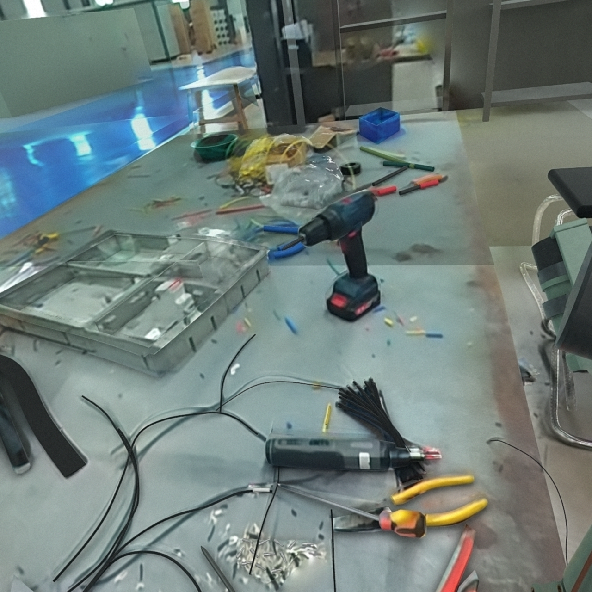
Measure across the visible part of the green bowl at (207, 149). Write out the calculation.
Real span ≈ 17.7 cm
Edge pixels: (195, 150), (235, 143)
Span in the image = √((235 - 195)² + (150 - 143)²) = 41 px
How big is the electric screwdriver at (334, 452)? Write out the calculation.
Real span ≈ 20.4 cm
Edge pixels: (264, 448), (430, 458)
Span in the image = √((430 - 264)² + (458 - 448)²) = 166 px
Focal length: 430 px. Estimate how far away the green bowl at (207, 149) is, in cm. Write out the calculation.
Distance = focal length · real span / span in the image = 430 · 17.7 / 41 = 185.6 cm
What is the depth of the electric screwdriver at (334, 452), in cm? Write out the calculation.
Distance = focal length · real span / span in the image = 430 · 20.4 / 166 = 52.8 cm
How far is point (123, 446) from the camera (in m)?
0.626
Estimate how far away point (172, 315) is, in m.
0.876
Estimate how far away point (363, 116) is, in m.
1.881
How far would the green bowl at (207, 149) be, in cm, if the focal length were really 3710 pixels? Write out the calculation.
Distance = focal length · real span / span in the image = 3710 · 17.7 / 41 = 1601.6 cm
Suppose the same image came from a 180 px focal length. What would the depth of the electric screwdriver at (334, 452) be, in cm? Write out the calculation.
Distance = focal length · real span / span in the image = 180 · 20.4 / 166 = 22.1 cm
